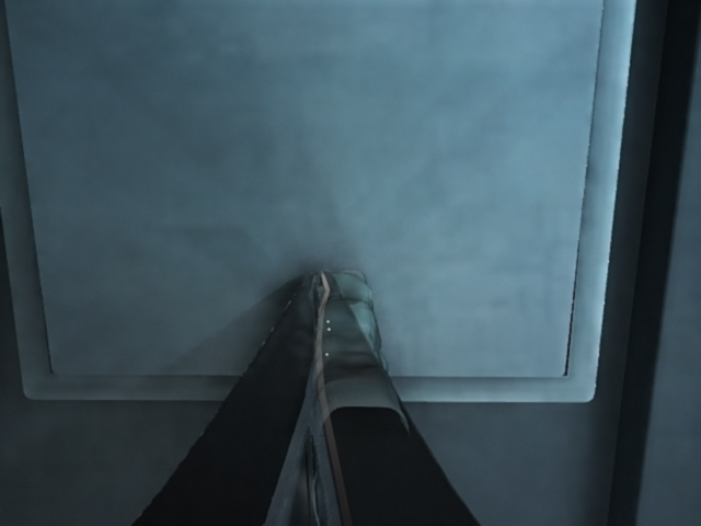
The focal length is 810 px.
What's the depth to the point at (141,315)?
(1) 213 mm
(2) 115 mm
(2) 115 mm
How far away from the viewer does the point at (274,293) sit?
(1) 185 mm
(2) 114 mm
(2) 114 mm
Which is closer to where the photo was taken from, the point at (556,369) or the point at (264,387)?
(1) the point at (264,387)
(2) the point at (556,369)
(1) the point at (264,387)
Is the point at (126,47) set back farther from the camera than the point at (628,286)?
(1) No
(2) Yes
(1) No
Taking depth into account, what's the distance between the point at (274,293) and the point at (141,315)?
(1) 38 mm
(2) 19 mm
(2) 19 mm
